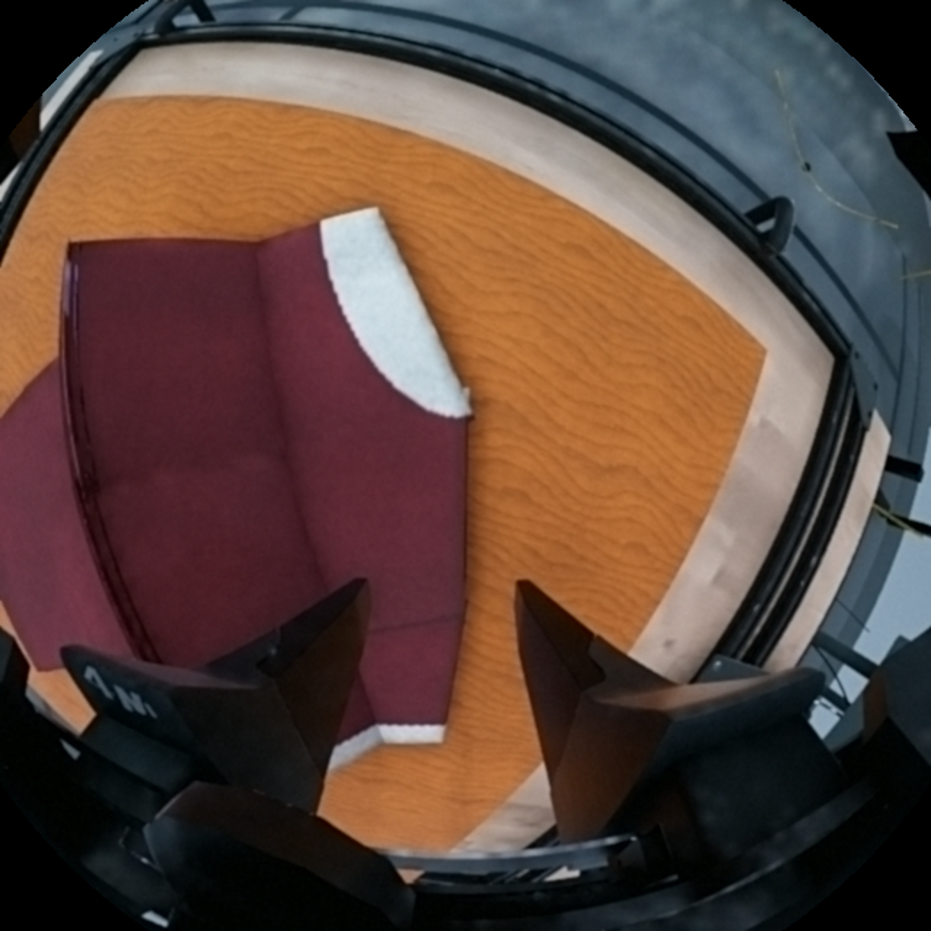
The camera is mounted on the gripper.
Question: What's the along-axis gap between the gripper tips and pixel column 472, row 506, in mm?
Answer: Approx. 52 mm

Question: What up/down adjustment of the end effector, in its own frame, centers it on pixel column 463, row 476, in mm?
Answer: 21 mm up

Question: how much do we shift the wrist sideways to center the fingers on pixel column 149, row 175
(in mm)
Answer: 164 mm to the left

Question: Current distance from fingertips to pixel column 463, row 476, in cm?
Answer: Approx. 5.0 cm

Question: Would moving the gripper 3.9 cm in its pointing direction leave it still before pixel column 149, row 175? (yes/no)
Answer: Yes

